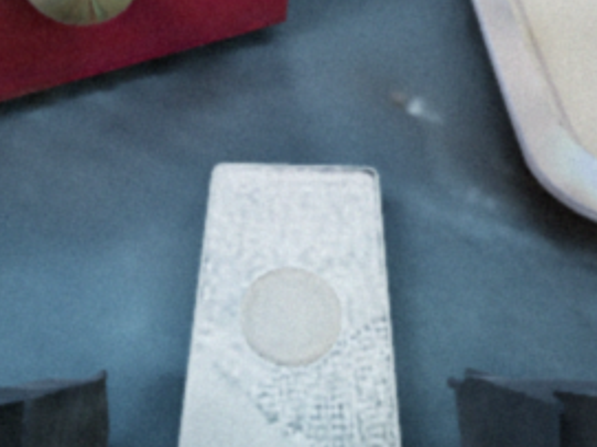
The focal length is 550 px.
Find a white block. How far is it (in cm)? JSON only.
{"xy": [263, 415], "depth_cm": 9.3}
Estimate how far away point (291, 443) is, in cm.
9.0
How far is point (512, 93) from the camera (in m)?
0.146
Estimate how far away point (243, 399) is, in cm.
9.4
